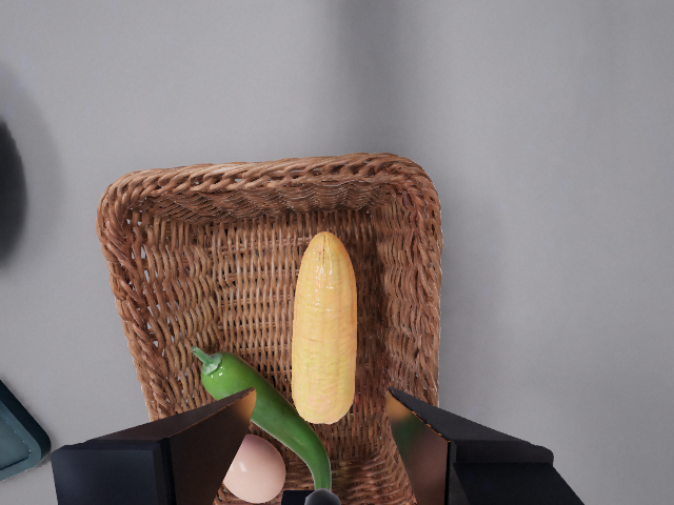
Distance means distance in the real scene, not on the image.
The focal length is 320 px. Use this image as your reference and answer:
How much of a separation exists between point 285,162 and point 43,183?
20.2 centimetres

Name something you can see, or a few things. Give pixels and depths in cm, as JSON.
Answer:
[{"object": "yellow vegetable", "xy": [318, 286], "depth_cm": 20.2}]

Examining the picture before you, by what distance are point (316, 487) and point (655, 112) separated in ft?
1.215

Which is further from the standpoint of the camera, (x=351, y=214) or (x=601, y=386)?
(x=601, y=386)

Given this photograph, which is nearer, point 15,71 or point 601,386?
point 15,71

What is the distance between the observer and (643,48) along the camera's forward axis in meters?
0.218

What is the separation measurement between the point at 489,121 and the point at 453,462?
0.218m

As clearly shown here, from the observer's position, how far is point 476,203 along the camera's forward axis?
9.63 inches

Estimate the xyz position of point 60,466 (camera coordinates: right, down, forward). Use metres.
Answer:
(-0.076, 0.059, 0.089)

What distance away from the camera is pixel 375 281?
9.68 inches

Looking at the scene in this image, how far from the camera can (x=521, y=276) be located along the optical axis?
0.259 m

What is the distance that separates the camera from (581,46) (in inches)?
8.57

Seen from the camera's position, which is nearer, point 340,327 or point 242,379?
point 340,327

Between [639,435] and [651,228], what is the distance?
0.196 m

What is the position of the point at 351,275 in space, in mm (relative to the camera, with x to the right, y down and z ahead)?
(9, 15, 211)

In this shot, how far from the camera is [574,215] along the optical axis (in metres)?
0.247

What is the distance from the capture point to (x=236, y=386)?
0.231 metres

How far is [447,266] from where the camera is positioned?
25.7 cm
